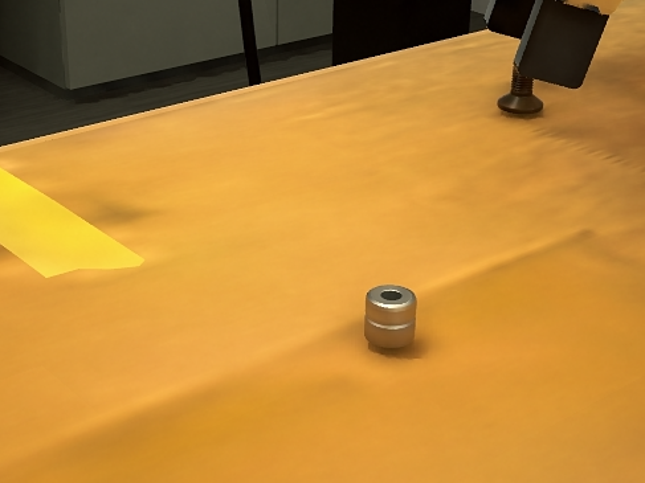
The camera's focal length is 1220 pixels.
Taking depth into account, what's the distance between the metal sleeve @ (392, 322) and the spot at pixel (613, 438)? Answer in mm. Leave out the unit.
52
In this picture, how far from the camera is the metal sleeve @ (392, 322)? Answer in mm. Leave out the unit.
261
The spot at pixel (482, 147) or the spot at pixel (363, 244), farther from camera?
spot at pixel (482, 147)
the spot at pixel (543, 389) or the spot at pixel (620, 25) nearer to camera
spot at pixel (543, 389)
